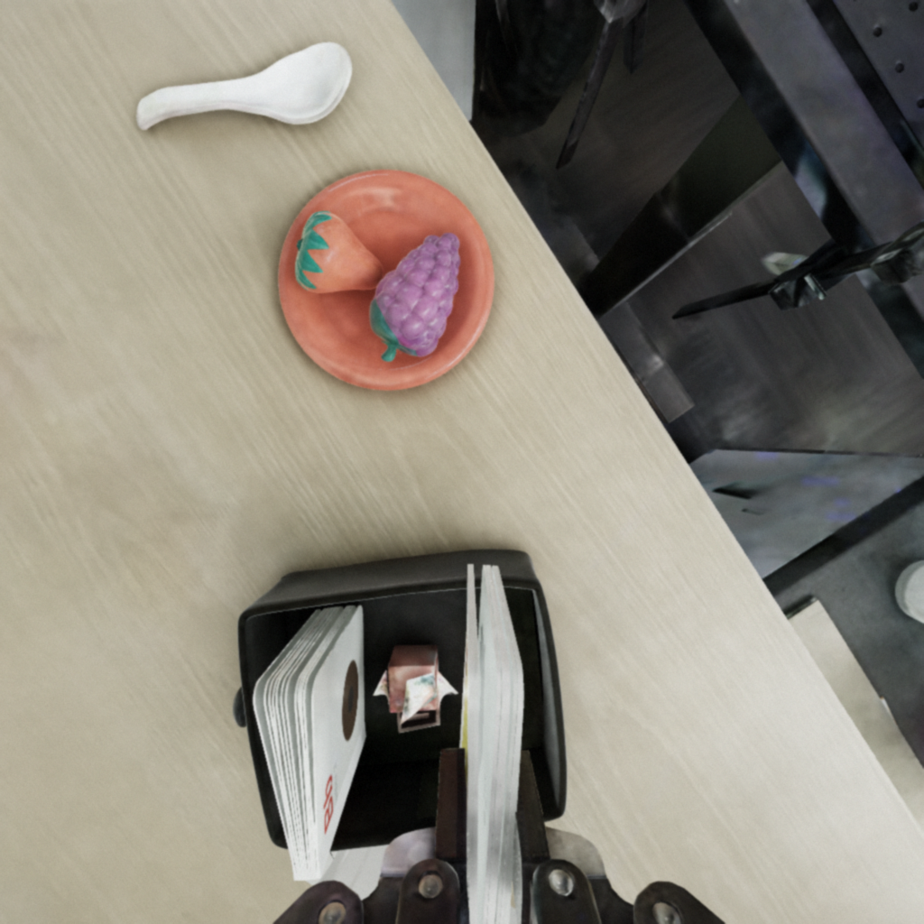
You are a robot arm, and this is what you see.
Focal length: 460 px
What's the minimum gripper opening that fits around the strawberry toy at pixel 318,250? 41 mm
Let's figure out how wide the purple grape toy at pixel 417,279 is. 44 mm
Give me a length estimate for the purple grape toy at pixel 417,279. 77 mm
Say which is nearer to the lens: the white board book at pixel 323,666 or the small reddish-brown cube at pixel 406,676. The white board book
